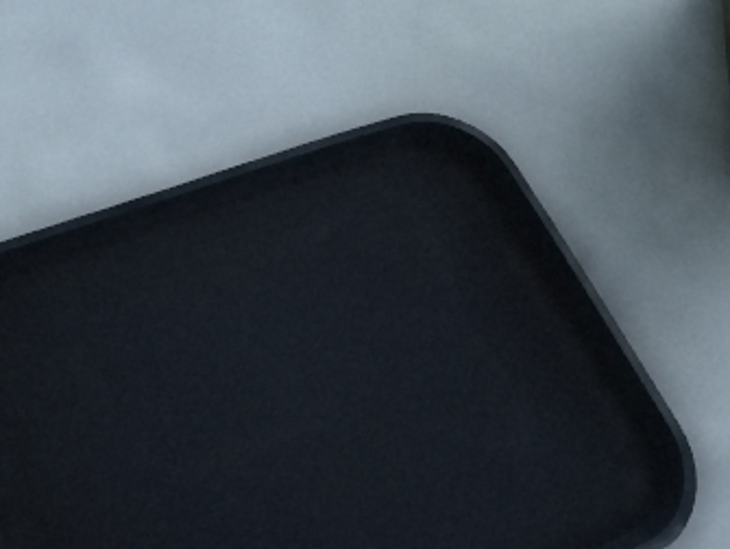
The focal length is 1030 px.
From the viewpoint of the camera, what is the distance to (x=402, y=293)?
33.9 cm

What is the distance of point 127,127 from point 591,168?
0.165m

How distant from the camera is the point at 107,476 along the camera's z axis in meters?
0.294

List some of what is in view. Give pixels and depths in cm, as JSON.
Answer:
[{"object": "black rectangular tray", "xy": [136, 467], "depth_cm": 29.6}]

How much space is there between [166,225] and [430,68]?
0.395 feet

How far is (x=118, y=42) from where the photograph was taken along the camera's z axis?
0.360 meters

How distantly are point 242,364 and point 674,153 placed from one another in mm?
181

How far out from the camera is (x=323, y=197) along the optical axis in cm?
34.7

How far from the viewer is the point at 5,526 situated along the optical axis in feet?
0.921

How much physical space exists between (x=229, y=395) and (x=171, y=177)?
7.9 cm

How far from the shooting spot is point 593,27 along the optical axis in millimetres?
409

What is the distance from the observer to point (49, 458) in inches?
11.48

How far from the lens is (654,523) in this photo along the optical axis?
32.0 centimetres

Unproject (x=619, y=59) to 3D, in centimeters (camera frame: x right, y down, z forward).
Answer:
(9.5, -8.2, 40.5)

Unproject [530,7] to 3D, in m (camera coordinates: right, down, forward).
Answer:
(0.063, -0.104, 0.407)
